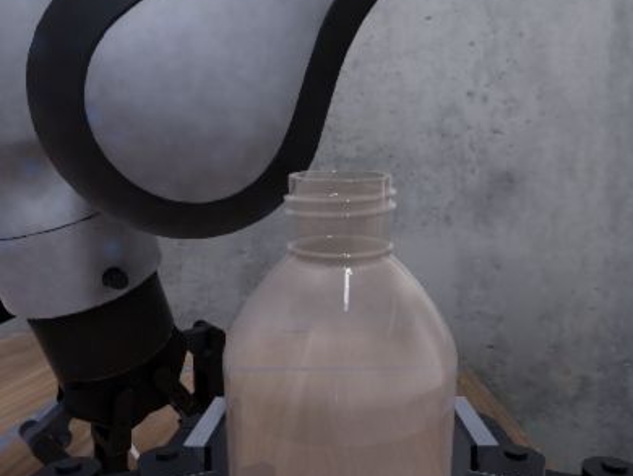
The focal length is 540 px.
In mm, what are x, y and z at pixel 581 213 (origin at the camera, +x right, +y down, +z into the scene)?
(455, -41, 916)

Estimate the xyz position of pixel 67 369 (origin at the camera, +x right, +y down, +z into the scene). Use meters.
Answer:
(-0.139, 0.074, 0.307)

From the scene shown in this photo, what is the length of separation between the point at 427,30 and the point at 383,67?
0.311ft

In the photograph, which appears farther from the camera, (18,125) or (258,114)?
(18,125)

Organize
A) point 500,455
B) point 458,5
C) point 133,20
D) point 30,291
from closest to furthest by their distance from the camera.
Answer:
1. point 500,455
2. point 133,20
3. point 30,291
4. point 458,5

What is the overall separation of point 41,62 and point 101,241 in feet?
0.385

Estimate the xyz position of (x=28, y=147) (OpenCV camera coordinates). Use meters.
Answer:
(-0.129, -0.040, 0.251)

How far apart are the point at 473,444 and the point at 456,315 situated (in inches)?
33.10

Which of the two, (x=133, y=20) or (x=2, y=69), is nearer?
(x=133, y=20)

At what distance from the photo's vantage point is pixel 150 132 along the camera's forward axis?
173 mm

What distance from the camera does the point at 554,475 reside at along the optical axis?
114mm

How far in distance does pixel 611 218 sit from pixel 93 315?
884 millimetres

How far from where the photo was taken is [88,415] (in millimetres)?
326

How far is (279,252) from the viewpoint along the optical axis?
3.084 ft

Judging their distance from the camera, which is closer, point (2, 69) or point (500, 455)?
point (500, 455)

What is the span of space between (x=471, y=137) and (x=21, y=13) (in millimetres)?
786

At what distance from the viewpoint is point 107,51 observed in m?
0.168

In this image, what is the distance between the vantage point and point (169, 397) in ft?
1.169

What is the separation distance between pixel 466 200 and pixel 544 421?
41.4 centimetres

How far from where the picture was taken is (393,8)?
0.918m

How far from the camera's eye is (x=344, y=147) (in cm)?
92.9

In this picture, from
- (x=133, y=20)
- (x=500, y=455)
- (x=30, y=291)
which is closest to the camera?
(x=500, y=455)

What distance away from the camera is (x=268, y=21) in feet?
0.580
